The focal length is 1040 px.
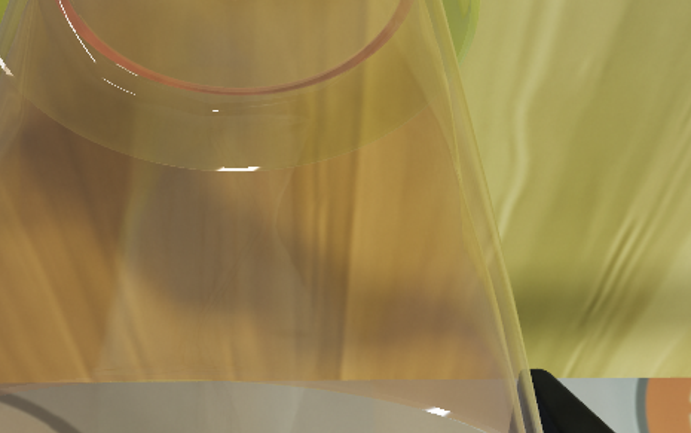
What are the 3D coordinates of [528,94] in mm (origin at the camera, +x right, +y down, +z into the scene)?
(63, -42, 369)

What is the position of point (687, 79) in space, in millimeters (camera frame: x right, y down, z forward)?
(117, -47, 367)

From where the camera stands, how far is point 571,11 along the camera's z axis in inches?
13.20

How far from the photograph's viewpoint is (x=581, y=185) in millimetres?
419

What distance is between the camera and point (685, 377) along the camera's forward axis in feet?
1.910

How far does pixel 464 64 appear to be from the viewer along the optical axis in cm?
35.5

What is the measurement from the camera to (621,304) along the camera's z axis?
506 millimetres

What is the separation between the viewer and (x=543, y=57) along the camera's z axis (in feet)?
1.159

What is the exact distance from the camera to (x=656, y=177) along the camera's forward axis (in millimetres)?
417

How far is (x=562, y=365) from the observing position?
0.564 metres

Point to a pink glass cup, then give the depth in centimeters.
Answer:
(251, 137), 9.5 centimeters
